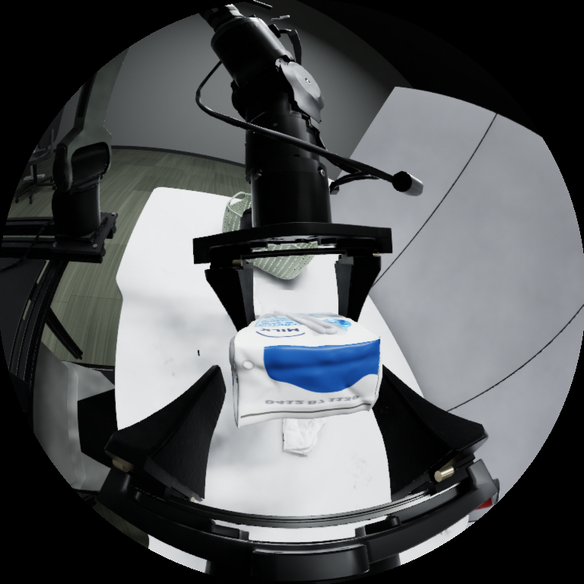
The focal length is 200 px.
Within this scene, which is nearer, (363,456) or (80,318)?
(363,456)

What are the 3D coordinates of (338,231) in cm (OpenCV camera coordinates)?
(2.8, -3.7, 11.9)

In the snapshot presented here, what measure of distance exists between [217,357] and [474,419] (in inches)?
20.79

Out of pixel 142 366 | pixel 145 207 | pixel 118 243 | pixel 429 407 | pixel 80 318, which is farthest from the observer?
pixel 118 243

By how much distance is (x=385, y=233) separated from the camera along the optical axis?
131mm

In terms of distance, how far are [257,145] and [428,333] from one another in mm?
481

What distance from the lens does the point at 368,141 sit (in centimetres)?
53.0

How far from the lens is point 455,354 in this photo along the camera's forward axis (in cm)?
32.4

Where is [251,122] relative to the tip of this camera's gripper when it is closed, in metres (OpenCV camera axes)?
(-0.033, -0.173, 0.005)

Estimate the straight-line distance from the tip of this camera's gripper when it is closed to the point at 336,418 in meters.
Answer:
0.223

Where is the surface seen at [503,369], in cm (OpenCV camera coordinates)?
(41.0, 15.0, 21.8)

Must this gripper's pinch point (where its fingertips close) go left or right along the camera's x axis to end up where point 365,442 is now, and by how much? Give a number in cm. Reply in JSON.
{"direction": "right", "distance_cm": 11.4}

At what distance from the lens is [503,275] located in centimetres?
23.9

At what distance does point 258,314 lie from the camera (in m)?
0.321

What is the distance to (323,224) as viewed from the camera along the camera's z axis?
0.115 m

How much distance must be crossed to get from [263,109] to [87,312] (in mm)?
1283

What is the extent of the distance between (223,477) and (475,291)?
517 mm

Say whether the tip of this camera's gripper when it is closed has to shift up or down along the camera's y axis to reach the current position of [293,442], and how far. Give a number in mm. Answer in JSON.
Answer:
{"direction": "down", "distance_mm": 138}

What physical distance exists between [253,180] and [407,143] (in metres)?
0.580

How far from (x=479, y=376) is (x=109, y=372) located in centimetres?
117.4

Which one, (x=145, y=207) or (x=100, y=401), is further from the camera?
(x=100, y=401)

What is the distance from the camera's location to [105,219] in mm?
250

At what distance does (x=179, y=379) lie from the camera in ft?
0.685

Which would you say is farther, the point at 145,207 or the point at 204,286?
the point at 145,207

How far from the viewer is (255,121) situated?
0.353 ft

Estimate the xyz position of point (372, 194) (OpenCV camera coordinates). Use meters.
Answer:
(0.246, -0.300, 0.540)

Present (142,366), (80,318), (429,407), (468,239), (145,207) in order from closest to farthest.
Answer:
(429,407)
(142,366)
(468,239)
(145,207)
(80,318)
